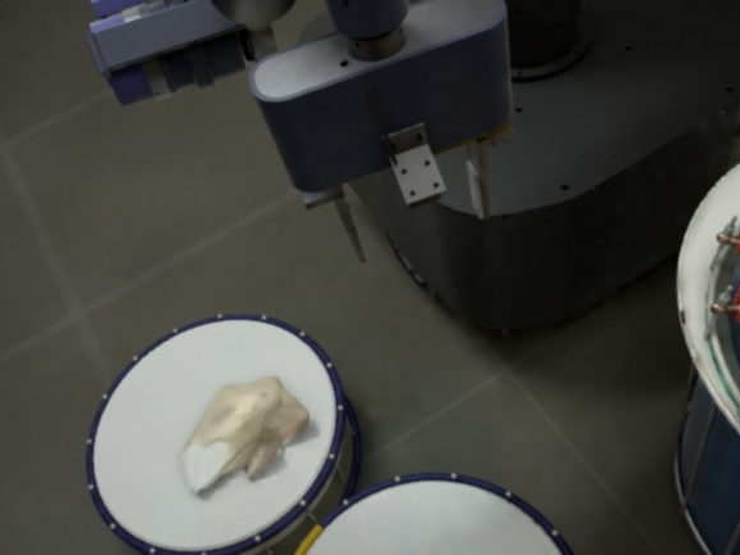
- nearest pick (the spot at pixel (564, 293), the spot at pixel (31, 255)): The spot at pixel (564, 293).
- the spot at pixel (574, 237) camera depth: 1.17 m.
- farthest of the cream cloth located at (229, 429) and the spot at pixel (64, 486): The spot at pixel (64, 486).
